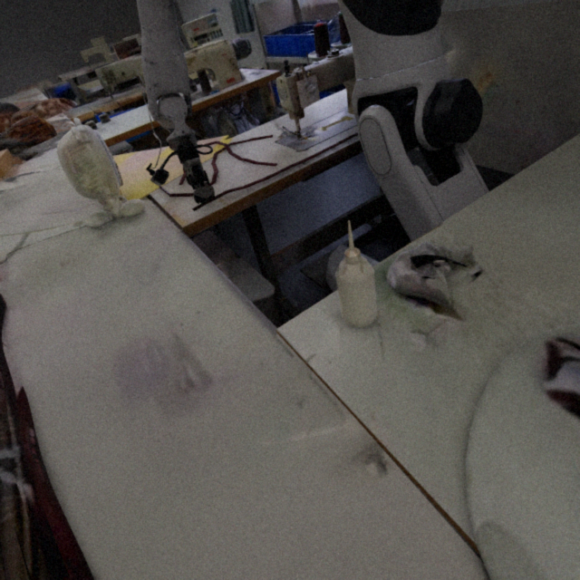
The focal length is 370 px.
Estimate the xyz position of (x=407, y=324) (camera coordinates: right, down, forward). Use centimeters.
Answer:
(19.8, 5.9, 62.3)

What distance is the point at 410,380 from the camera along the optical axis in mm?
546

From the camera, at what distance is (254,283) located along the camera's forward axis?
122.6cm

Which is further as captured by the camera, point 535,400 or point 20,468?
point 20,468

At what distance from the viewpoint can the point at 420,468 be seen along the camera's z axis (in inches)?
17.84

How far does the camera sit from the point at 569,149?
3.066 ft

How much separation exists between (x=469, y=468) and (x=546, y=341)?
220mm

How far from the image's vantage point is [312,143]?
1316 millimetres

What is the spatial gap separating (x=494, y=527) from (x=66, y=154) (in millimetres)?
1247

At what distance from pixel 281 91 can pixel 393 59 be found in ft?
1.55

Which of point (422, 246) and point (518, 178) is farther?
point (518, 178)

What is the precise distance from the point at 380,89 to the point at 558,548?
0.94 metres

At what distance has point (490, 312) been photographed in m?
0.61

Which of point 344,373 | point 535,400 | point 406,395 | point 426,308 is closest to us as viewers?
point 535,400

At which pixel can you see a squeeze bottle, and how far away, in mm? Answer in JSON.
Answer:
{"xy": [352, 295], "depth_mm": 589}

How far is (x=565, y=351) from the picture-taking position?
0.48 m

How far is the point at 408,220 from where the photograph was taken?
1069 mm

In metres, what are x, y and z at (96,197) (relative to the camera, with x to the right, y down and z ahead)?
(-0.595, -0.286, 1.134)
